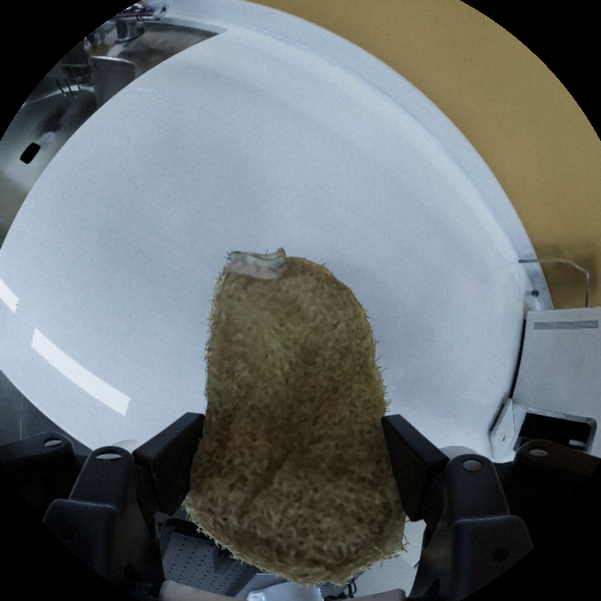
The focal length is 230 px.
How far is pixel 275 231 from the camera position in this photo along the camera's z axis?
0.642 ft

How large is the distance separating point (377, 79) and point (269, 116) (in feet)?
0.789

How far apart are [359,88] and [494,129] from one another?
0.249m

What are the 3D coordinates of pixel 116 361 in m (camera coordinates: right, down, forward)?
(-0.147, 0.049, 0.142)

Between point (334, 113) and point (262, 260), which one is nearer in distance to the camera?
point (262, 260)

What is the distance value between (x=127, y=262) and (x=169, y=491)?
17.1cm

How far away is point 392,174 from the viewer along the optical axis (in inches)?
9.99

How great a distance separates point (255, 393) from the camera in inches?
3.01

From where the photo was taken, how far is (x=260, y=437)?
67mm

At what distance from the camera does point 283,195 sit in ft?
0.658

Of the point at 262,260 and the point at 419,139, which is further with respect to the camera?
the point at 419,139

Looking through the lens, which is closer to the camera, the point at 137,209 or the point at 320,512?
the point at 320,512

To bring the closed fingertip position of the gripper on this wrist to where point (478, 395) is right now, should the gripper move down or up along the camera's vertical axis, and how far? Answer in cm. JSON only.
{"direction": "down", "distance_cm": 11.4}

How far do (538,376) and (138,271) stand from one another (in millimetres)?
702

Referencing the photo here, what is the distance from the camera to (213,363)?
0.085 m

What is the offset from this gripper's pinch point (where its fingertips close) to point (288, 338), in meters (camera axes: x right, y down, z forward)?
(-0.002, -0.039, 0.003)

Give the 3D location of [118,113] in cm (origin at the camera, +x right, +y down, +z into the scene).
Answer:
(-19.8, -20.3, 14.0)

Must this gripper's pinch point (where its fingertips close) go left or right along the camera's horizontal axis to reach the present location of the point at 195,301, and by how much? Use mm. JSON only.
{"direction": "left", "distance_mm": 79}

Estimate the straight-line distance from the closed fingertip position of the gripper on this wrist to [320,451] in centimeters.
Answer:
1.8

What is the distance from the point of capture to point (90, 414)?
0.127 metres

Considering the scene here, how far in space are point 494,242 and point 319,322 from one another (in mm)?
487

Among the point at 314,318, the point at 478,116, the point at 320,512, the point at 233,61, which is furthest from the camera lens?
the point at 478,116

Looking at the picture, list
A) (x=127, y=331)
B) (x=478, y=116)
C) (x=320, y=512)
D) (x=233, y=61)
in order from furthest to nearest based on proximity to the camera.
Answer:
(x=478, y=116) > (x=233, y=61) > (x=127, y=331) > (x=320, y=512)

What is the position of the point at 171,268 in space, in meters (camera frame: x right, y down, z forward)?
(-0.101, -0.025, 0.164)

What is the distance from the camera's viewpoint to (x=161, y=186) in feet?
0.531

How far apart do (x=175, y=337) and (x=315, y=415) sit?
0.135m

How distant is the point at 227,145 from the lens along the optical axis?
184 millimetres
